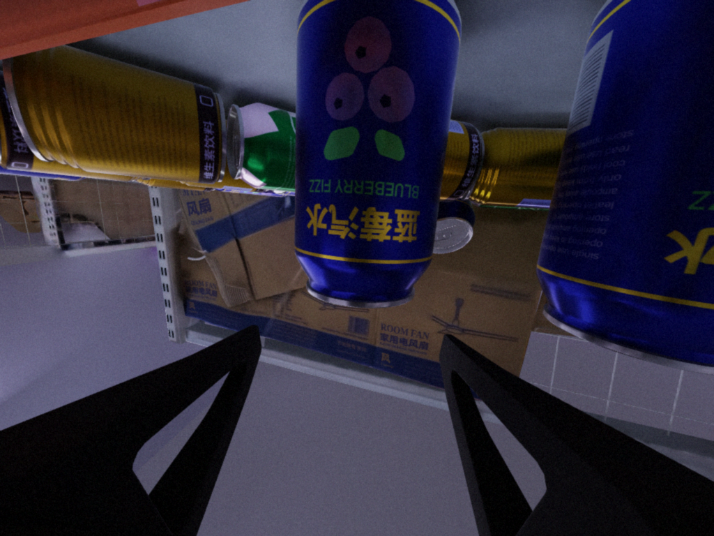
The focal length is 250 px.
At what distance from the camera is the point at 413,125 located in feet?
0.281

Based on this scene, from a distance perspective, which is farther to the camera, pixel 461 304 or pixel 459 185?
pixel 461 304

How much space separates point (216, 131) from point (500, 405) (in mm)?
206

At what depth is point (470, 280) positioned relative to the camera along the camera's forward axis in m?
0.338

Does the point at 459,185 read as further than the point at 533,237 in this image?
No

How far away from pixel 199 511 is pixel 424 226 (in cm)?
11.8

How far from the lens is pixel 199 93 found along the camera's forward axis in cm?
16.3

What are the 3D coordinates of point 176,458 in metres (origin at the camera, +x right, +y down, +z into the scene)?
(-0.057, 0.061, 0.081)

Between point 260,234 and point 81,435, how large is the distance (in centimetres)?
42.5

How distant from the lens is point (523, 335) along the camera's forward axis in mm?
323

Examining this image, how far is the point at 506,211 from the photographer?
319 mm

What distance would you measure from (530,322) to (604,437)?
0.320m

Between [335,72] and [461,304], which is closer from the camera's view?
[335,72]

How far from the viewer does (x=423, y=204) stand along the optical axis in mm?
96

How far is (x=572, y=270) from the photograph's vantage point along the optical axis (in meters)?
0.086

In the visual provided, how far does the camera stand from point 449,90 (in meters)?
0.093

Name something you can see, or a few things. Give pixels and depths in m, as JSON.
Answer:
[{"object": "blue can", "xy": [400, 107], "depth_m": 0.083}]

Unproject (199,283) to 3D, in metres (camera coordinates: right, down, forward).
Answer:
(-0.312, 0.030, 0.506)
